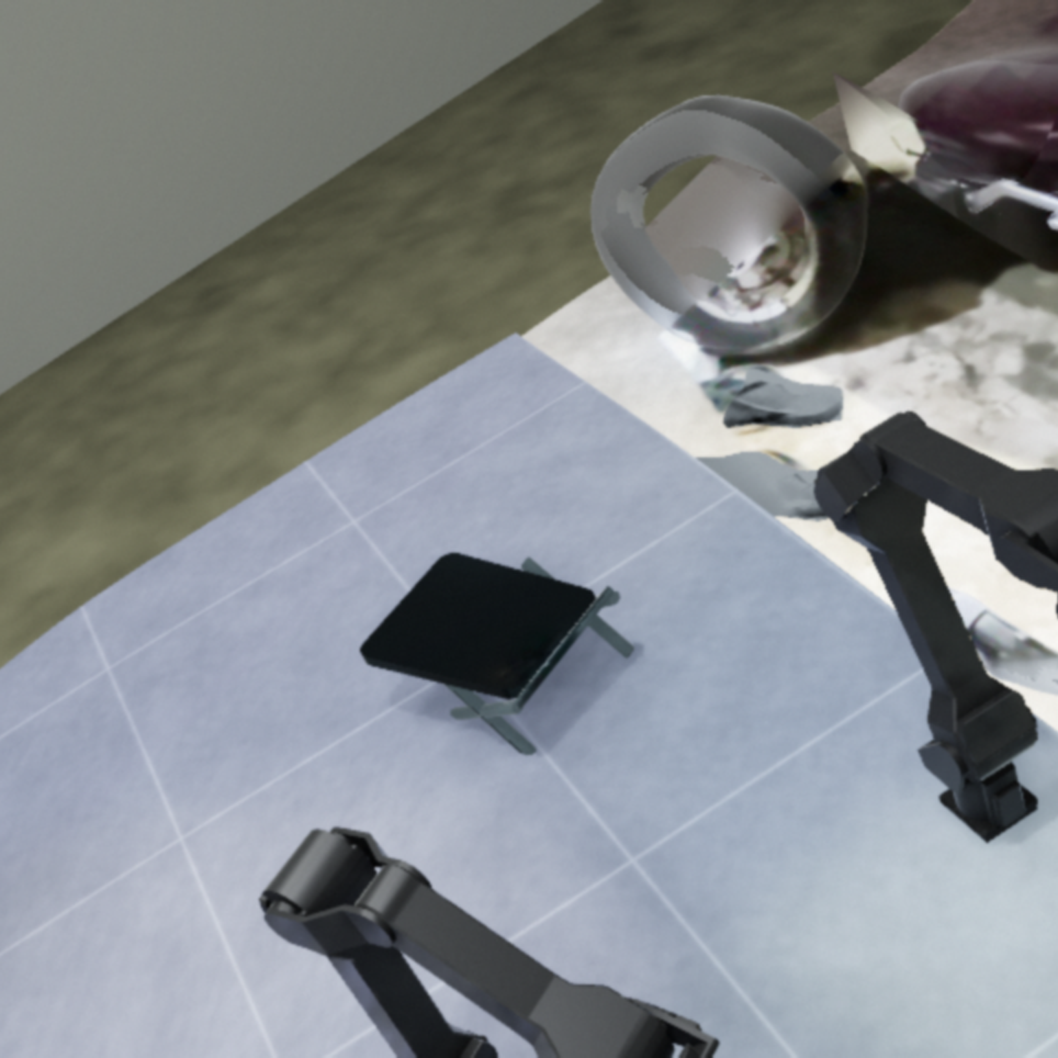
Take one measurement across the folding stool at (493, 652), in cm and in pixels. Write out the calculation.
True size ≈ 20.2 cm
Opposite edges: (453, 717), (545, 571)
Size in pixels = sqrt((545 - 453)^2 + (717 - 571)^2) = 173 px
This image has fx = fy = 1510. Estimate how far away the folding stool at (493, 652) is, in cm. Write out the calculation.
Distance from the camera = focal length * true size / size in pixels = 1510 * 20.2 / 173 = 176.3 cm
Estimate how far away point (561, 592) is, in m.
1.71
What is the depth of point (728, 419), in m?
2.27
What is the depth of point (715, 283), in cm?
236.7
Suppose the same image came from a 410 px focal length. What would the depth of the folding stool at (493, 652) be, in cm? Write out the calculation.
Distance from the camera = focal length * true size / size in pixels = 410 * 20.2 / 173 = 47.9 cm
